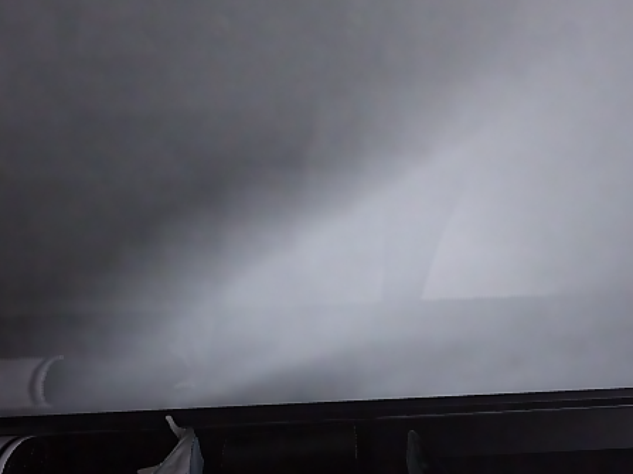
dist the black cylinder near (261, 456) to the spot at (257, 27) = 10 cm
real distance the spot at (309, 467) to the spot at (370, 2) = 10 cm
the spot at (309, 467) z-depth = 9 cm
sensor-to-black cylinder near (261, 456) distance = 9 cm
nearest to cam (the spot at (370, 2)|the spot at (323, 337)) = the spot at (370, 2)
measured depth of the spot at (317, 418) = 10 cm
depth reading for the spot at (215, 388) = 9 cm
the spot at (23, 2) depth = 2 cm
